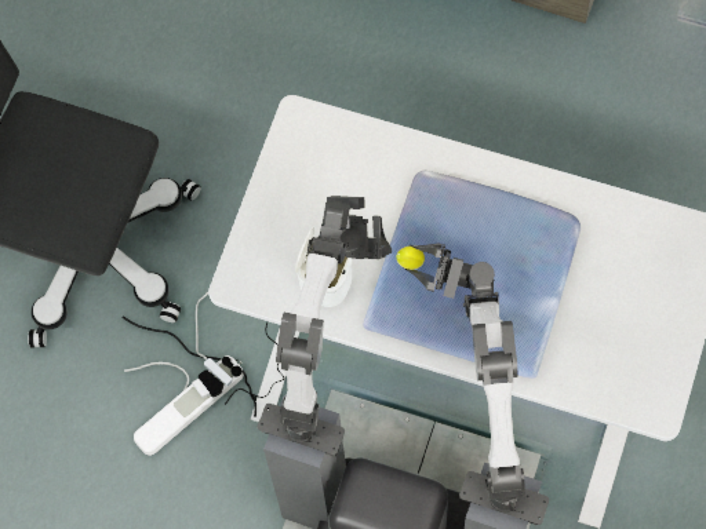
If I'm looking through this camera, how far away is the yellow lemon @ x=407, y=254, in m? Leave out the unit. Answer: 4.34
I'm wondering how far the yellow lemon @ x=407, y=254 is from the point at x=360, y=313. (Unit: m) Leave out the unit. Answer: 0.24
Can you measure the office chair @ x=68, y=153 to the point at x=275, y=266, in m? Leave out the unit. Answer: 0.74
